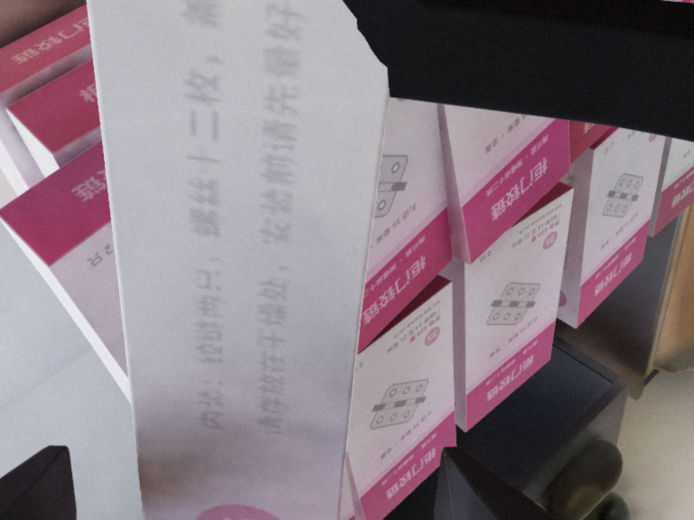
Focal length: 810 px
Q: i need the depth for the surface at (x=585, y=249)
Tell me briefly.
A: Close to 404 mm.
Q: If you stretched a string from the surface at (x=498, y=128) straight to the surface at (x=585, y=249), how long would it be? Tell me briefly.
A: approx 135 mm
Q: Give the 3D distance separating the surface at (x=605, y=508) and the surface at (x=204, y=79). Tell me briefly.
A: About 1425 mm apart.
